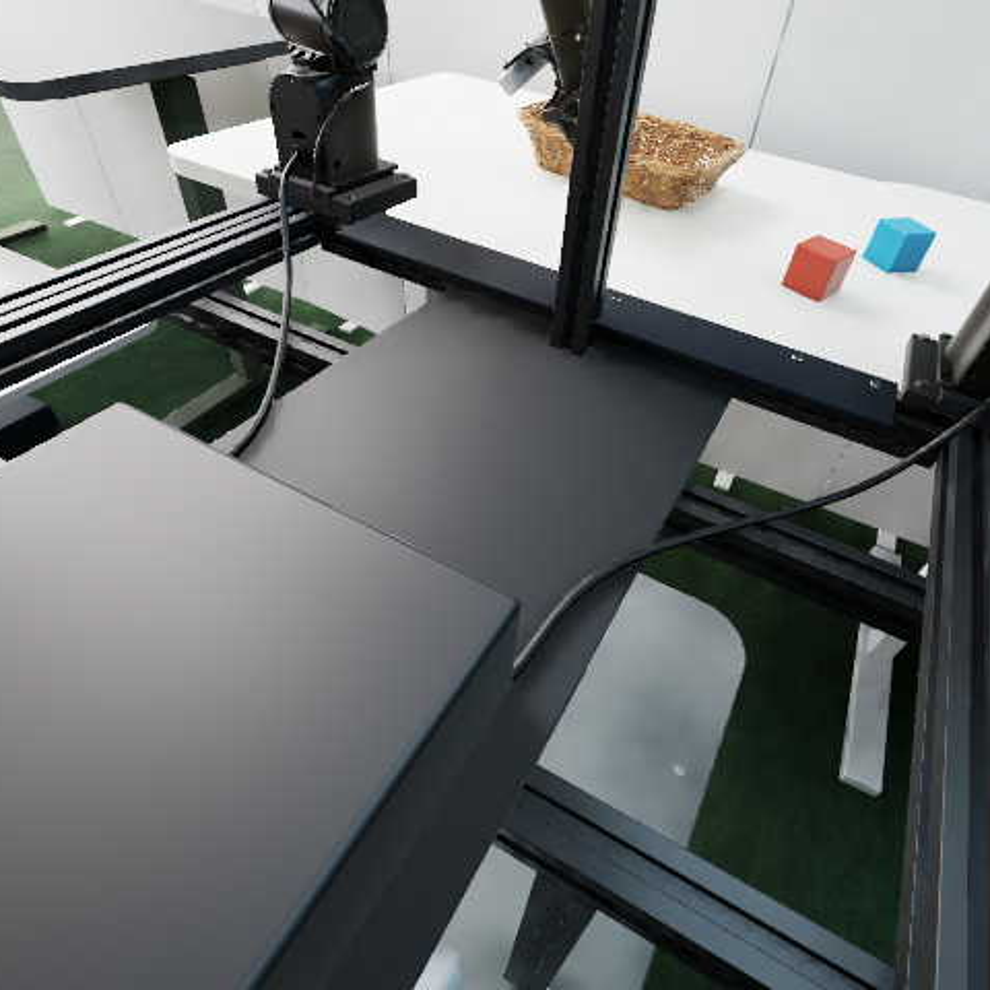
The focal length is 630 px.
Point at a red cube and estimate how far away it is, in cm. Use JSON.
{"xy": [826, 275], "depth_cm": 67.7}
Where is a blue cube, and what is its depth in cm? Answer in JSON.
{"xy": [902, 248], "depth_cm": 75.3}
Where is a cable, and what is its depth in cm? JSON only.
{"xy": [698, 535], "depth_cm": 37.3}
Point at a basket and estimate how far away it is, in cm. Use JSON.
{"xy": [689, 180], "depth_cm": 79.7}
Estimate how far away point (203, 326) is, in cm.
53.1
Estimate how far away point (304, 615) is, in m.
0.23
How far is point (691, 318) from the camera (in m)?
0.52
